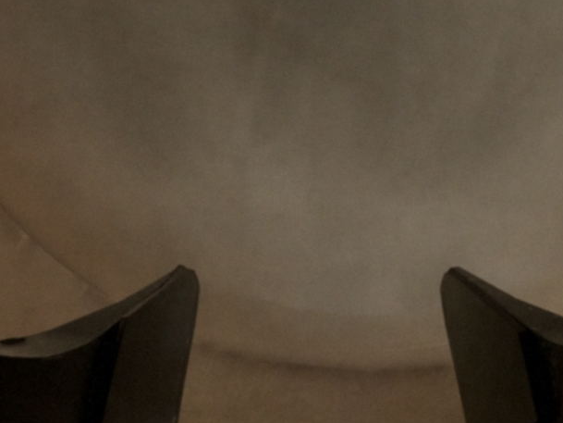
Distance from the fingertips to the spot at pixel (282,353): 13 centimetres.
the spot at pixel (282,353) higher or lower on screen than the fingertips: Lower.
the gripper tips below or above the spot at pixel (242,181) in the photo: Below.
